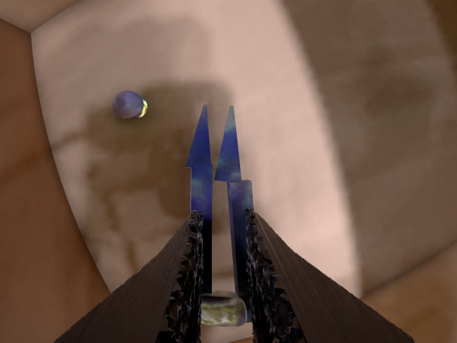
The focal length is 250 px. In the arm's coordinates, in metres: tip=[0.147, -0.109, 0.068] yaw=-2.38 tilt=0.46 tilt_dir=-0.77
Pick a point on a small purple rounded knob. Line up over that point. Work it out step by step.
Small purple rounded knob: pixel (122, 107)
Spot straight below the gripper: (224, 199)
Offset right in the picture ≈ -0.054 m
Offset up in the picture ≈ 0.053 m
Picture right, in the arm's axes = (cos(yaw), sin(yaw)) = (cos(-2.38), sin(-2.38)) = (-0.724, -0.690)
Picture up, in the arm's axes = (-sin(yaw), cos(yaw)) = (0.690, -0.724)
Move = offset right * picture right + offset up * picture up = -0.054 * (-0.724, -0.690) + 0.053 * (0.690, -0.724) = (0.076, -0.001) m
Goal = tip + move = (0.147, -0.109) + (0.076, -0.001) = (0.223, -0.110) m
Length of the move = sqrt(0.076^2 + (-0.001)^2) = 0.076 m
Already lined up (within 0.02 m)? 0.076 >= 0.02, so no
